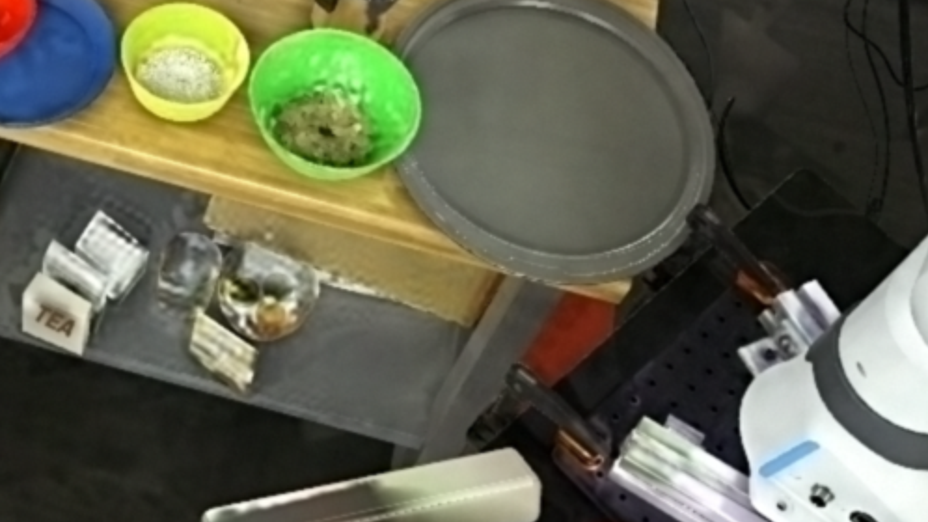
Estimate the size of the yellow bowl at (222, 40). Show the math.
True size: about 11.8 cm
Opposite edges: (122, 62), (249, 62)
Size in the image = 249 - 122 = 127 px
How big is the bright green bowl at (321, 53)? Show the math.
True size: about 14.5 cm
Opposite edges: (264, 136), (404, 66)
Size in the image = sqrt((404 - 264)^2 + (136 - 66)^2) = 157 px
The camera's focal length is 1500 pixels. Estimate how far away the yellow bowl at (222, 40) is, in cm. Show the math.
Depth = focal length * true size / size in the image = 1500 * 11.8 / 127 = 139.4 cm
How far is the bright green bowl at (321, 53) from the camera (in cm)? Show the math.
Depth = focal length * true size / size in the image = 1500 * 14.5 / 157 = 138.5 cm
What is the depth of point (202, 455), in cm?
203.6
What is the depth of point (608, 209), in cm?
141.4
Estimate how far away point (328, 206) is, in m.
1.380
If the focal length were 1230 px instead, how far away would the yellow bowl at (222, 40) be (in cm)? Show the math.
Depth = focal length * true size / size in the image = 1230 * 11.8 / 127 = 114.3 cm
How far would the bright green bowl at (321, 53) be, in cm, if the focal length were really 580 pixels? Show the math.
Depth = focal length * true size / size in the image = 580 * 14.5 / 157 = 53.6 cm
